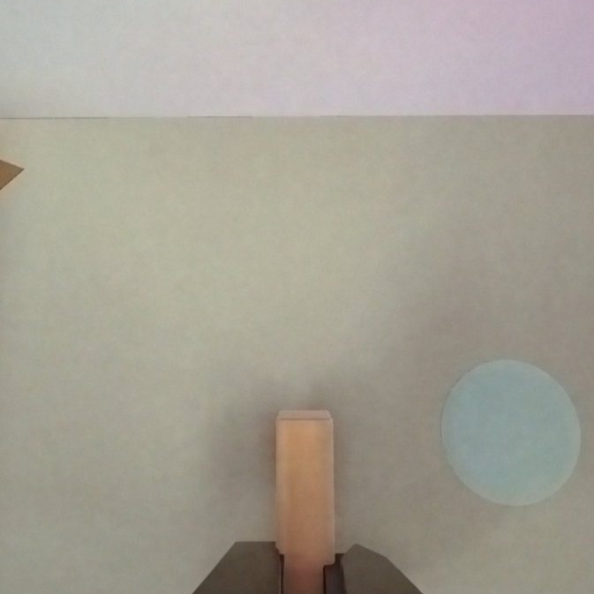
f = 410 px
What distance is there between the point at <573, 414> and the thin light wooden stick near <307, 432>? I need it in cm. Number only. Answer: 7.0
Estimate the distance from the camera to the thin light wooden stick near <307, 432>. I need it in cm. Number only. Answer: 7.8
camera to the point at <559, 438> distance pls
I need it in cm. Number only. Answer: 10.2
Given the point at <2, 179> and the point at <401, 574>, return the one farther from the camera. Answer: point at <2, 179>
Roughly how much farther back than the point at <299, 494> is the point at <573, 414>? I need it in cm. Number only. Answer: 2.5
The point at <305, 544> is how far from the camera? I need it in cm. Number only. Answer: 7.6
